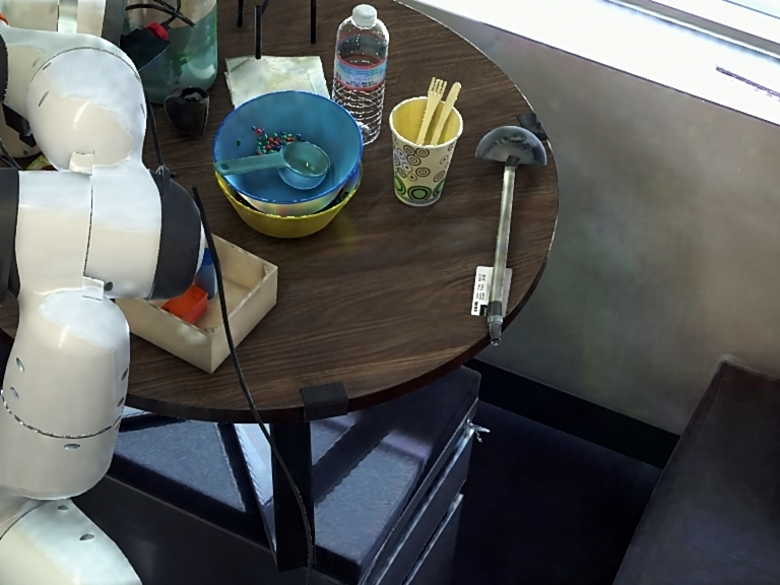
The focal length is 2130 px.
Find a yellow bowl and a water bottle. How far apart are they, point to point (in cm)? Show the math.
Yellow bowl: at (282, 229), depth ≈ 250.3 cm
Water bottle: at (366, 55), depth ≈ 254.8 cm
Gap in the image plane ≈ 23.0 cm
Depth gap = 254.8 - 250.3 = 4.5 cm
Straight-line distance = √(gap in the image plane² + depth gap²) = √(23.0² + 4.5²) = 23.4 cm
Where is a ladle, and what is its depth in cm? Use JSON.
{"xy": [498, 286], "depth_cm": 250.7}
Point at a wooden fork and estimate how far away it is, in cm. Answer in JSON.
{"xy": [432, 98], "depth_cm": 256.5}
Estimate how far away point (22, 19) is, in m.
2.17
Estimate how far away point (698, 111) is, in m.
3.12
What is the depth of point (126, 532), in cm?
293.3
